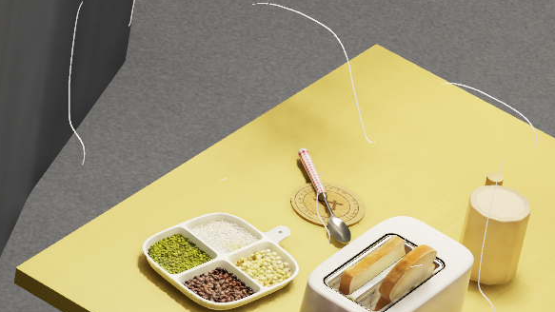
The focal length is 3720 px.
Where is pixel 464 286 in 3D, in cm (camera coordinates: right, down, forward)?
(23.0, 16.1, 457.2)

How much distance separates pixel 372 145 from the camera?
504.3 cm

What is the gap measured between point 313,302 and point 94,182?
1.753m

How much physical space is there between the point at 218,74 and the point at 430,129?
145.7 cm

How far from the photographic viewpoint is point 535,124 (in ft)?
21.487

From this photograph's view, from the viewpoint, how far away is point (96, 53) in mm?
6276

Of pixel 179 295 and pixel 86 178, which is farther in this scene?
pixel 86 178

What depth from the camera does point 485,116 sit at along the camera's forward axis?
514.7 cm

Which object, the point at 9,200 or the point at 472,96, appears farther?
the point at 9,200

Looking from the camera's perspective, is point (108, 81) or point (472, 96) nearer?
point (472, 96)

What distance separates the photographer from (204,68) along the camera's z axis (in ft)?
21.405

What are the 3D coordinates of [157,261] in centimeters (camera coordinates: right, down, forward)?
(-15.2, 13.4, 472.0)

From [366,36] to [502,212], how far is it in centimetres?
195.2

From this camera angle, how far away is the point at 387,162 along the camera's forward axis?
5.014m

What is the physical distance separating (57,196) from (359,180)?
1.258 meters

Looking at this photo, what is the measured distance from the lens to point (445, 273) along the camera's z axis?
14.885 feet

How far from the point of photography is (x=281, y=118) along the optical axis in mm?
5061

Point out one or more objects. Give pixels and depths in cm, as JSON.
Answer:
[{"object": "utensil", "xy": [335, 229], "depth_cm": 485.3}, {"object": "white divided tray", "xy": [282, 232], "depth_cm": 479.8}, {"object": "toast slice", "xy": [399, 278], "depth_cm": 444.8}]
